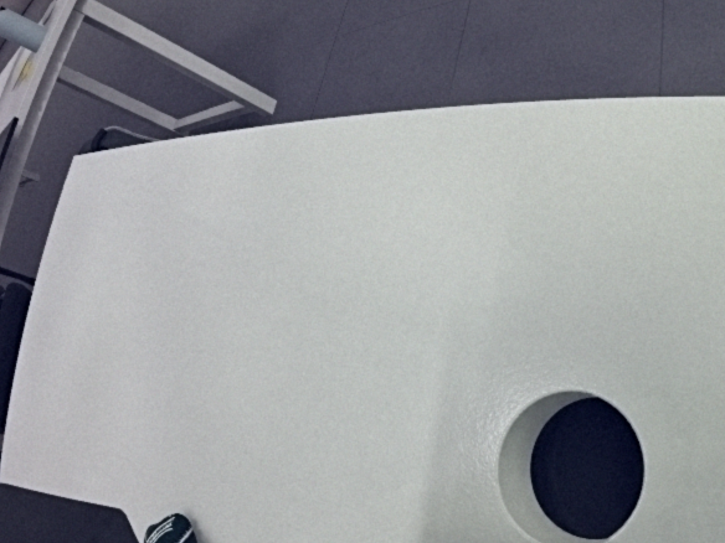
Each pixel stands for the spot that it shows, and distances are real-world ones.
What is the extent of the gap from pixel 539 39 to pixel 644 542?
1213 mm

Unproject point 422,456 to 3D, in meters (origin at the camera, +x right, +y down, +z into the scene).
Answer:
(0.021, 0.069, 0.217)

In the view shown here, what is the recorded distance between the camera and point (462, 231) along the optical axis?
231 mm

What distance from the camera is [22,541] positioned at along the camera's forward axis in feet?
0.152

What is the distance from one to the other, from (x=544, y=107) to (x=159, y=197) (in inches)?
12.62

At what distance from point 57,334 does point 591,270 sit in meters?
0.534

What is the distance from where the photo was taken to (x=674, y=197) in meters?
0.173

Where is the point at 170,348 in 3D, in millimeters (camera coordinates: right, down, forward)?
(-124, 49, 371)

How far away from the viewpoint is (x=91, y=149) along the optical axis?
1.516 metres

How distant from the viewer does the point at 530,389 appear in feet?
0.633

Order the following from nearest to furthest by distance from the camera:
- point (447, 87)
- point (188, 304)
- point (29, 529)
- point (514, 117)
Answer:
1. point (29, 529)
2. point (514, 117)
3. point (188, 304)
4. point (447, 87)

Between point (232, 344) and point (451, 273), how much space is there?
145 mm

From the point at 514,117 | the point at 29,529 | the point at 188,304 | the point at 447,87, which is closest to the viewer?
the point at 29,529

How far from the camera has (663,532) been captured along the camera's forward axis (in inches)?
5.85

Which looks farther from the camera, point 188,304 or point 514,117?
point 188,304

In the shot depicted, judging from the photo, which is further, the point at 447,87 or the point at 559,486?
the point at 447,87

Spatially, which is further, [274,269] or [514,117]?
[274,269]

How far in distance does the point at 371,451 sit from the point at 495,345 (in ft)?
0.228

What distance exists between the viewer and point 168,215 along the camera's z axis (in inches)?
16.69

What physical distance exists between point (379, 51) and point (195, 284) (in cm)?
133.3

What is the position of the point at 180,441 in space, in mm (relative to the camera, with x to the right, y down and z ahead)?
(-110, 100, 338)

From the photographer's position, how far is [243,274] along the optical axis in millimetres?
330

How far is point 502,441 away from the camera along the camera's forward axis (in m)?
0.196
